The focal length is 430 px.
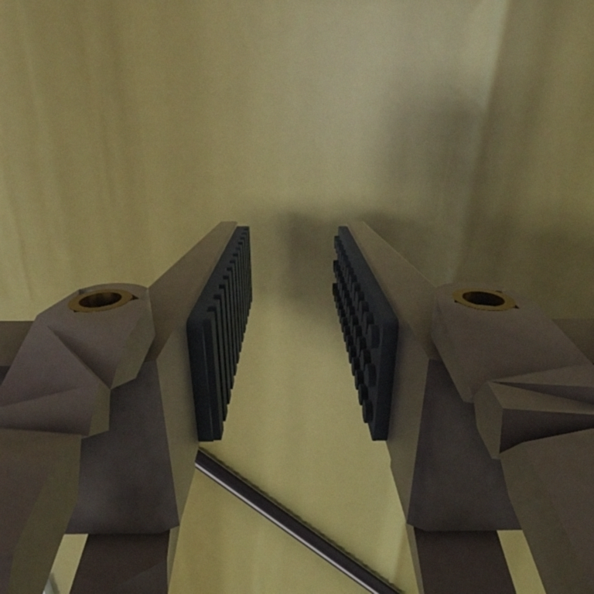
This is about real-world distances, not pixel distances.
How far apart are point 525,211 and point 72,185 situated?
15.5 centimetres

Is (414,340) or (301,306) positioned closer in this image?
(414,340)

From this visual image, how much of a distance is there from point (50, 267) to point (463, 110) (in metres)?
0.163

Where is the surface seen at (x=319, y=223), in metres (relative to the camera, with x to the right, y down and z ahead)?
(0.007, -0.024, 0.142)

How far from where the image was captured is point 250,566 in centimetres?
21.5

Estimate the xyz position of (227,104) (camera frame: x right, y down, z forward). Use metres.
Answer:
(-0.022, -0.061, 0.134)

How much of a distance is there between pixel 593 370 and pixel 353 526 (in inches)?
7.29

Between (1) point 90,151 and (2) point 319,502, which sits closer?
(1) point 90,151

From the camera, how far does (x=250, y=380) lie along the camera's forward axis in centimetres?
17.2

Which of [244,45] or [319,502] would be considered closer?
[244,45]

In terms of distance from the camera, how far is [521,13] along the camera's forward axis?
0.359ft

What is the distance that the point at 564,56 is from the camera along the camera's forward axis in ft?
0.363

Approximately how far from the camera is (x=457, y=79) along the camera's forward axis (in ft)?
0.387

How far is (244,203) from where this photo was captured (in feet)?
0.476

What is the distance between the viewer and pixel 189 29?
129 mm

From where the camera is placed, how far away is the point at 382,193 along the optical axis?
13.4 cm

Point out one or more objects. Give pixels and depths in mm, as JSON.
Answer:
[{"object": "black pencil", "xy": [269, 506], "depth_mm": 189}]

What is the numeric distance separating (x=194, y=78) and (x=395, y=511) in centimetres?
18.2
